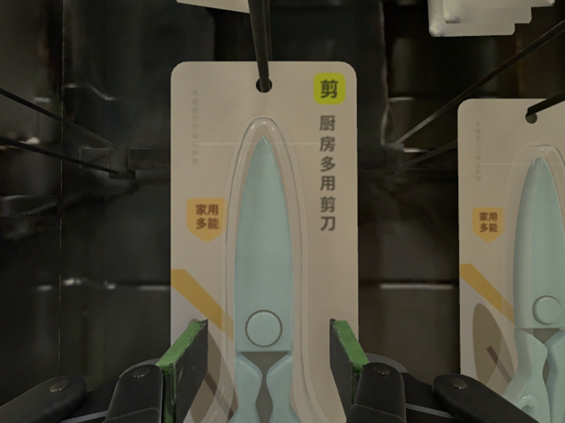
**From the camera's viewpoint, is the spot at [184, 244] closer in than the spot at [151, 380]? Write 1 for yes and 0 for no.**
0

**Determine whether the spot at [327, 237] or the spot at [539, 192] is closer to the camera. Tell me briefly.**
The spot at [327, 237], by the look of it.

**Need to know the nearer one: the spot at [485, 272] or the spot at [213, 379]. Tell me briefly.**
Should be the spot at [213, 379].

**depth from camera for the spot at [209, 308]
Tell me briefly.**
Looks like 0.127 m.

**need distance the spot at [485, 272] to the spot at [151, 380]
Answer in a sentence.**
It comes to 0.189 m.

